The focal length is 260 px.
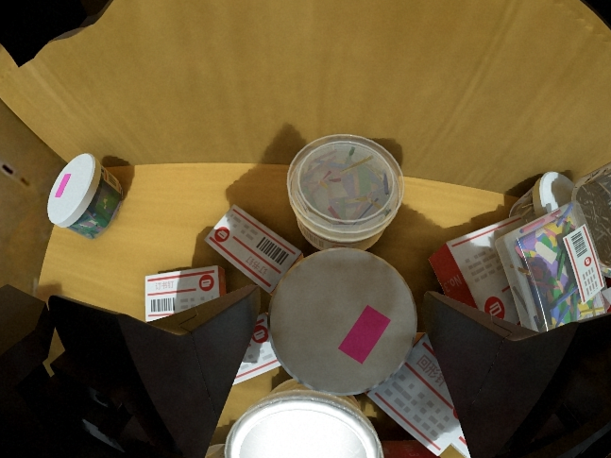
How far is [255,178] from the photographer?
6.65 inches

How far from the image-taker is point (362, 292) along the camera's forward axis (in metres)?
0.096

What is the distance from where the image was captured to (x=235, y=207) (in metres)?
0.149

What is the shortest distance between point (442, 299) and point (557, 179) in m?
0.129

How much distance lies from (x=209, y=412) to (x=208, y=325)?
0.028 meters

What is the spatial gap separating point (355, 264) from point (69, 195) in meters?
0.194

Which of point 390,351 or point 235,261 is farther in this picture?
point 235,261

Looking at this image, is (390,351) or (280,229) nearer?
(390,351)

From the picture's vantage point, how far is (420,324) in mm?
127

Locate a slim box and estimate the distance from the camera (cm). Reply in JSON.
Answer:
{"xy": [254, 249], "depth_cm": 13.8}

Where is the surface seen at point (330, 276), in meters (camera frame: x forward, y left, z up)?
(0.099, -0.010, -0.018)

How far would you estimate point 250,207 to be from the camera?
0.161 m

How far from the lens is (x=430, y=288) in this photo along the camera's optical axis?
0.134m

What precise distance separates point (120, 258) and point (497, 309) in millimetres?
234

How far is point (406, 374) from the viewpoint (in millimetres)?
93

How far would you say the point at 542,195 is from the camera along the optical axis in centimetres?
10.7

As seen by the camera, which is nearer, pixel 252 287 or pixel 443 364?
pixel 443 364

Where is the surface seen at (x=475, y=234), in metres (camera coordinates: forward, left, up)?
(0.117, -0.089, -0.002)

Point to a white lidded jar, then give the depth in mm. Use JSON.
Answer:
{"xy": [343, 300], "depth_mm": 95}
